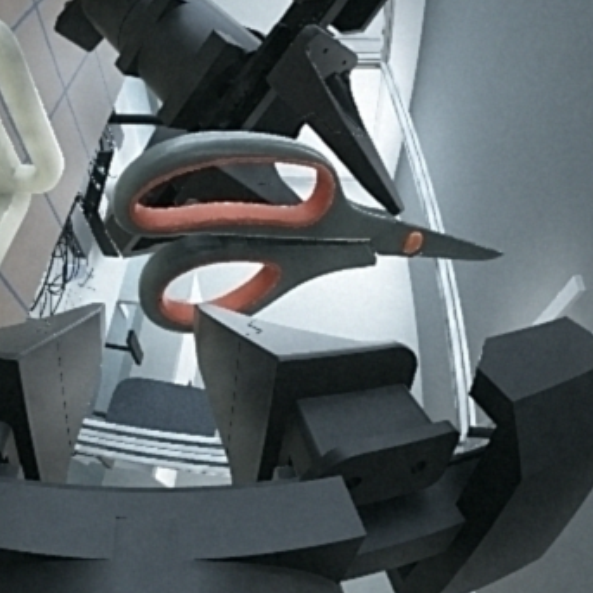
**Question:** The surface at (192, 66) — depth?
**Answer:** 174 mm

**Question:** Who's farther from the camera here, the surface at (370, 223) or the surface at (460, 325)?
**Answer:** the surface at (460, 325)

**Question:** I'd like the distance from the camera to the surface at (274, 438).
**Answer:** 87 mm

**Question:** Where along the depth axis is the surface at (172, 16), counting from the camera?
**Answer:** 176 mm

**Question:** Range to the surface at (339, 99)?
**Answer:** 188 mm

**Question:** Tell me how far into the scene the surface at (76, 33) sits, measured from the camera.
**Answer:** 215 mm

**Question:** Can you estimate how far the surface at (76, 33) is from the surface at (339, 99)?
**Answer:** 165 mm

